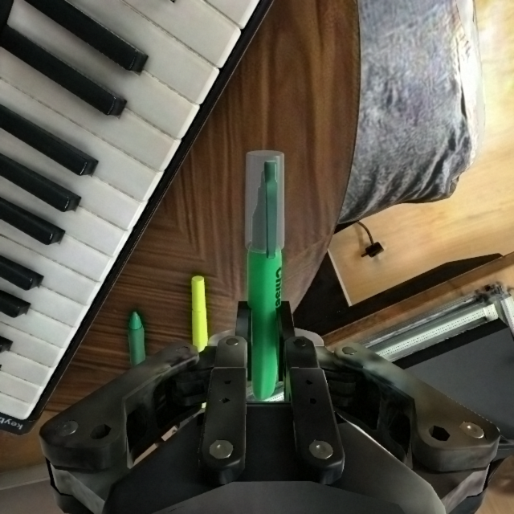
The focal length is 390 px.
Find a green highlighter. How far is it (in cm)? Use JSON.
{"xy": [271, 235], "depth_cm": 16.5}
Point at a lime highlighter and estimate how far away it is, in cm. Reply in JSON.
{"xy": [198, 289], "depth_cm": 25.8}
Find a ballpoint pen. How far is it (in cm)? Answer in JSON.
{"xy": [133, 328], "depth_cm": 27.3}
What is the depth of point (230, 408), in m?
0.11
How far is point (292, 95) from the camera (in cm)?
21.6
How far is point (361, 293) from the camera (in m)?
1.38
